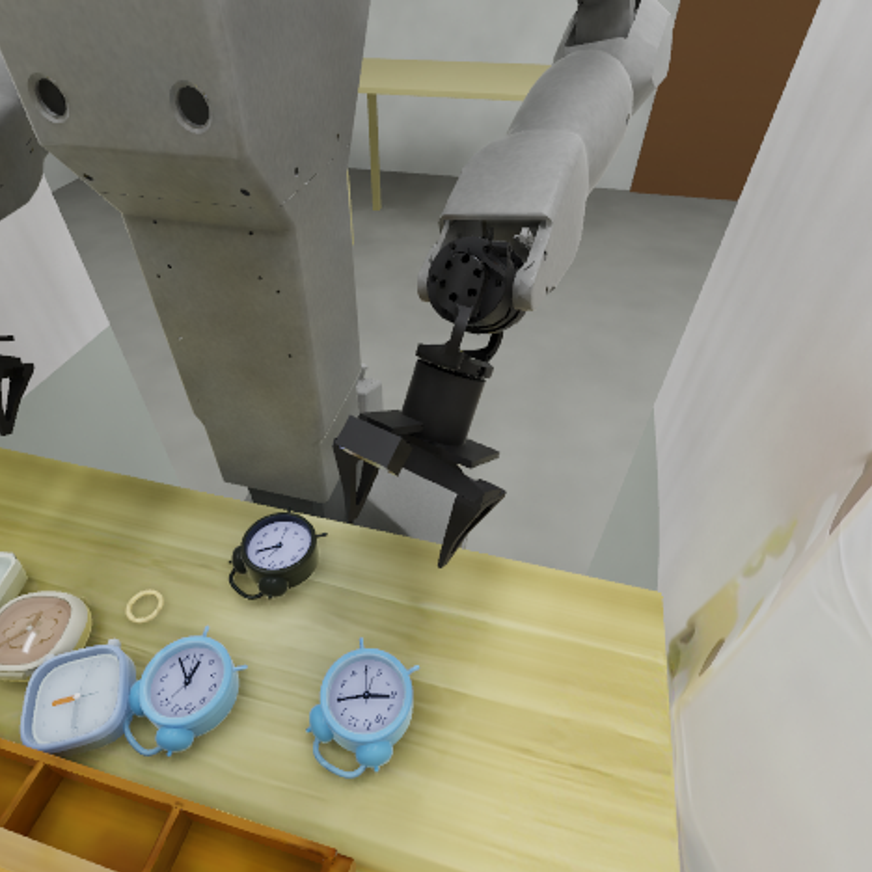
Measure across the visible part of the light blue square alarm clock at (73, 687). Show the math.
Actual span ≈ 9.6 cm
Opposite edges: (65, 652), (89, 750)
Apparent span = √((89 - 65)² + (750 - 652)²) = 101 px
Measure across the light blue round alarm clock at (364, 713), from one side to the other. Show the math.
Actual span ≈ 8.5 cm
Opposite edges: (320, 691), (404, 733)
Apparent span = √((404 - 320)² + (733 - 691)²) = 94 px
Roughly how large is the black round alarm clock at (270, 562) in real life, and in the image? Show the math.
Actual span ≈ 11.0 cm
Opposite edges: (245, 598), (304, 518)
Apparent span = √((304 - 245)² + (598 - 518)²) = 99 px
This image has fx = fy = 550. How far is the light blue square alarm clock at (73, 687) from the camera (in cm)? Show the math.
Distance = focal length · actual span / apparent span = 550 · 9.6 / 101 = 52.3 cm
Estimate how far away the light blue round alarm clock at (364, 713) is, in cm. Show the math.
Distance = focal length · actual span / apparent span = 550 · 8.5 / 94 = 49.7 cm
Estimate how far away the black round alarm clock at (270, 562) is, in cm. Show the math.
Distance = focal length · actual span / apparent span = 550 · 11.0 / 99 = 61.1 cm
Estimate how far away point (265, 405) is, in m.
0.666
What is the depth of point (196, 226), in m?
0.522
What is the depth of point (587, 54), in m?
0.523
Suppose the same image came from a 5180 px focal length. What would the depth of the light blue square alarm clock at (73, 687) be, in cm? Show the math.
Distance = focal length · actual span / apparent span = 5180 · 9.6 / 101 = 492.4 cm
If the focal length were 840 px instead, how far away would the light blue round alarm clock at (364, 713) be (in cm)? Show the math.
Distance = focal length · actual span / apparent span = 840 · 8.5 / 94 = 76.0 cm
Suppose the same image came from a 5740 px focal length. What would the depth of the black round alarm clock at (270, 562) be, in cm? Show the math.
Distance = focal length · actual span / apparent span = 5740 · 11.0 / 99 = 637.8 cm
